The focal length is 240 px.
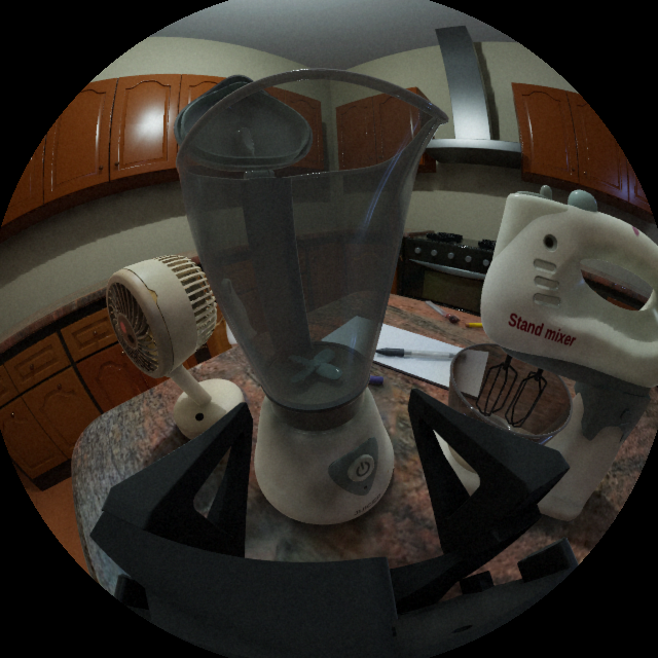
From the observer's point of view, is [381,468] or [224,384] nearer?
[381,468]

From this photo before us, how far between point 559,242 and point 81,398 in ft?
5.28

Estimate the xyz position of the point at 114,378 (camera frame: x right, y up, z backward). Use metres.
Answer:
(-1.141, -0.265, -0.875)

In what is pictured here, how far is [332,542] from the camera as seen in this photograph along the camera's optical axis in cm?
11.0

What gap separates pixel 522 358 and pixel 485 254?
1373 millimetres

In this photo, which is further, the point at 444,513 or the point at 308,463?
the point at 308,463

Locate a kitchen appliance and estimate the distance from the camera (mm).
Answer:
(289, 288), 64 mm

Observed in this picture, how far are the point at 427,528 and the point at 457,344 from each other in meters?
0.26

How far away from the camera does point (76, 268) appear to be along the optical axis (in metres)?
0.90

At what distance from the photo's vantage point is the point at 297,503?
0.379 feet

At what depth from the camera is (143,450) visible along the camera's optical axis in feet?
0.53

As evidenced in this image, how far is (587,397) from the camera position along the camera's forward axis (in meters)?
0.08

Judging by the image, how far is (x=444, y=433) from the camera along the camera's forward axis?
0.239 feet

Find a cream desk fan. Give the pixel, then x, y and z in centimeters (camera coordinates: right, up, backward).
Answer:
(154,335), at (-10.3, -0.4, -11.4)

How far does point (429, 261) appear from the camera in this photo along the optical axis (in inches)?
54.59

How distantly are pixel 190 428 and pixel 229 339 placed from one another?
1.21 metres

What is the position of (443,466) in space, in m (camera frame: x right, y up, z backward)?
(0.049, -0.059, -0.082)

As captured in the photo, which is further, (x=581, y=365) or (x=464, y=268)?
(x=464, y=268)

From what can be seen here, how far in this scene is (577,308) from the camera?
0.226 feet

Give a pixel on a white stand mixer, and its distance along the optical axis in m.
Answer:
(536,249), 0.077 m
